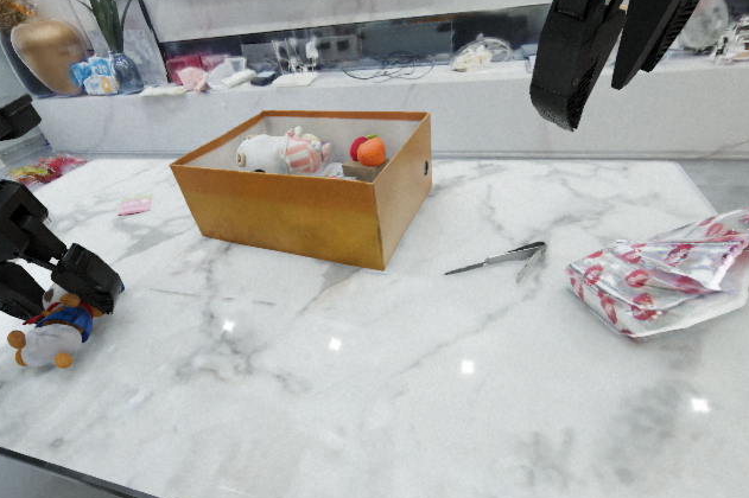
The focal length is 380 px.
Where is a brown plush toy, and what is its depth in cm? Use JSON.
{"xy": [68, 324], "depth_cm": 38.9}
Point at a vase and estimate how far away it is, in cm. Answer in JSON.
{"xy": [120, 71], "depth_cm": 185.8}
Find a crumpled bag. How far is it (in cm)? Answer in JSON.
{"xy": [704, 254], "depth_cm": 33.1}
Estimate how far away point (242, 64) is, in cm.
187.7
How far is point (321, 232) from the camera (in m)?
0.452
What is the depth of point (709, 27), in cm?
127.6
